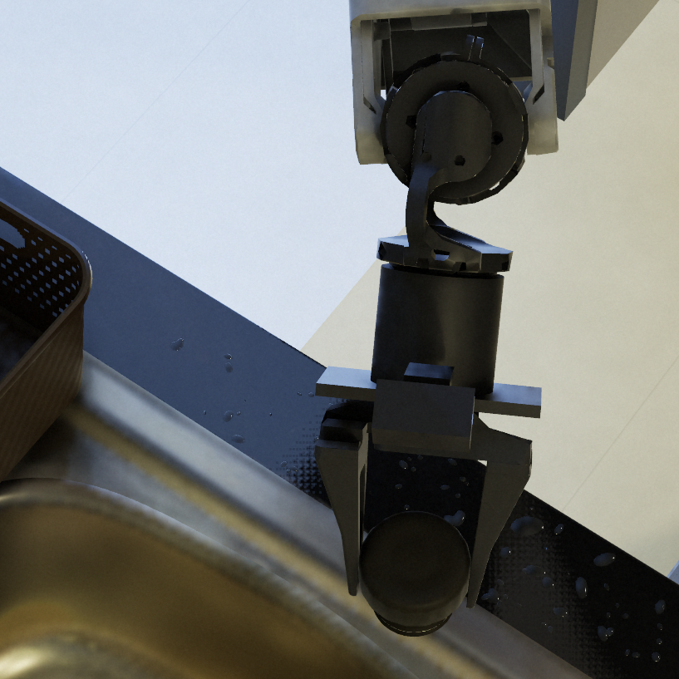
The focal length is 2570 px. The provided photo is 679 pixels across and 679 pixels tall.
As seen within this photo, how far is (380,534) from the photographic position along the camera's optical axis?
1.188 m

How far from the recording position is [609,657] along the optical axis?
4.480 ft

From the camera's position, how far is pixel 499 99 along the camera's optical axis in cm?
114.2

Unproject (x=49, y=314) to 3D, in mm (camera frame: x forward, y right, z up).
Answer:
(1445, -163, 14)

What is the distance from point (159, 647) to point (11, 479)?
0.166 m

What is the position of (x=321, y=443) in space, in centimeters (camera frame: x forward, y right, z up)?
(117.1, -0.8, -4.7)

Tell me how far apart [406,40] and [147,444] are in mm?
313

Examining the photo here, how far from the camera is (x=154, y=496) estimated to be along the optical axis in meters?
1.426

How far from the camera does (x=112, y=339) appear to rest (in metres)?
1.469

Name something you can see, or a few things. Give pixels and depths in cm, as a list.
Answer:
- black cylinder [418, 565]: 118.0 cm
- dark brown plastic basket [51, 366]: 138.4 cm

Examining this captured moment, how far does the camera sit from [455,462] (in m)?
1.426

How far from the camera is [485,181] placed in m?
1.146

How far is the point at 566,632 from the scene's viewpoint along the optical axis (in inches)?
54.06

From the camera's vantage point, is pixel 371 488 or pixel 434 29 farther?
pixel 371 488

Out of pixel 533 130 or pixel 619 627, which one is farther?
pixel 619 627

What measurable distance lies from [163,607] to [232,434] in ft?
0.397

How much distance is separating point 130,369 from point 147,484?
71mm

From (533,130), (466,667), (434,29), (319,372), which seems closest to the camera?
(533,130)
